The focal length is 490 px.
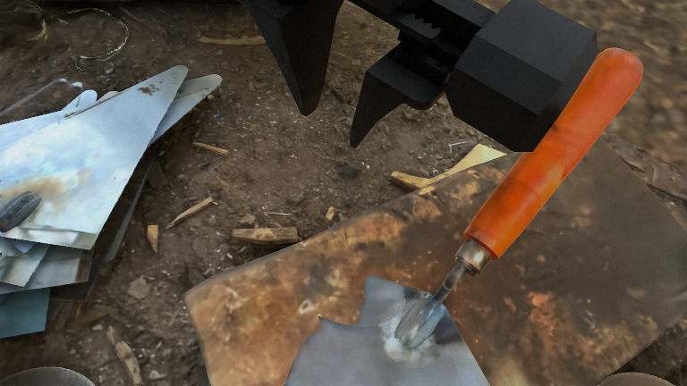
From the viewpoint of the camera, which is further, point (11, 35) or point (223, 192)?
point (11, 35)

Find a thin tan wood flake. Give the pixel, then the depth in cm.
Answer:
[123,353], 35.3 cm

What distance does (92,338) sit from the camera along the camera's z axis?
1.181 ft

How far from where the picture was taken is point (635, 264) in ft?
1.178

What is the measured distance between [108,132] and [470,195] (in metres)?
0.302

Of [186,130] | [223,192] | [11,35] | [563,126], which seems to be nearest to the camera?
[563,126]

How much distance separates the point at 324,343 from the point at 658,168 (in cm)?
40.6

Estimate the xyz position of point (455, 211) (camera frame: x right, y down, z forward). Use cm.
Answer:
(8.4, 1.4, 36.8)

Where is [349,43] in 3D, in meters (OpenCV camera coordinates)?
(0.007, -0.171, 0.564)

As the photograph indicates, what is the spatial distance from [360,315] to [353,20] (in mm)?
394

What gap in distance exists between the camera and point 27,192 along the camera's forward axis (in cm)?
37.7

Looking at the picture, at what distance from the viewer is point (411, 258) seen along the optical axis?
34.5cm

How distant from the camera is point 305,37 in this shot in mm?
231

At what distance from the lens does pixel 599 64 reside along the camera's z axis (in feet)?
1.024

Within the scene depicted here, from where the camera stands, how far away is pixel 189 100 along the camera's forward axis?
45.0cm

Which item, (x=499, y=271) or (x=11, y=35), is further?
(x=11, y=35)

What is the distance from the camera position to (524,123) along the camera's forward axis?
0.170 metres

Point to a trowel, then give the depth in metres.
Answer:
[63, 160], 0.397 metres

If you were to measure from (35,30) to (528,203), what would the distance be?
0.520m
